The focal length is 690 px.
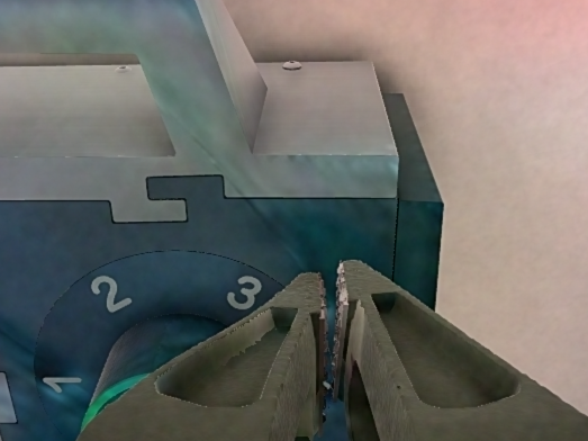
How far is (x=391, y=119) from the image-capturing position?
19.3 cm

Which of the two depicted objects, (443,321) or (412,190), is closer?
(443,321)

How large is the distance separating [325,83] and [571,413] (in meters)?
0.13

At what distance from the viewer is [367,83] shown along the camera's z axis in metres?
0.19

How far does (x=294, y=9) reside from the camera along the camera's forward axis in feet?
0.68

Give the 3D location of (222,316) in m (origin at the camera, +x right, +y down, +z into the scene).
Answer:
(-0.017, 0.023, 0.163)

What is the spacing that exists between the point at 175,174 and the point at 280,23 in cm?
8.4

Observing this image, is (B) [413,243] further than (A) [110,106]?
No

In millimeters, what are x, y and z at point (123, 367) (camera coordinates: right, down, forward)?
(-37, 32, 151)

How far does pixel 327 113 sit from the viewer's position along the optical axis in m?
0.17

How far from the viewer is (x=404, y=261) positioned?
0.15 metres

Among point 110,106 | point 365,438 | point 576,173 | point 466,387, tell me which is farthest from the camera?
point 576,173

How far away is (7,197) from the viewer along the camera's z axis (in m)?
0.15

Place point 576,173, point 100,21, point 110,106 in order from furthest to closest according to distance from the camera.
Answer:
1. point 576,173
2. point 110,106
3. point 100,21

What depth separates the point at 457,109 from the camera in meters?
0.22

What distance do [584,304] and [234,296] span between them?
0.16 meters

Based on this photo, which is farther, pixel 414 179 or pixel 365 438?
pixel 414 179

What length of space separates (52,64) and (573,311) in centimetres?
20.4

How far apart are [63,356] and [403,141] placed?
101mm

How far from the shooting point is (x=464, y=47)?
0.696 ft

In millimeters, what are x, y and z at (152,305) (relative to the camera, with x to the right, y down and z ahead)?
(-33, 20, 162)

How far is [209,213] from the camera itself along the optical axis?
0.15 m

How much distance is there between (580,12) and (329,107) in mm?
92
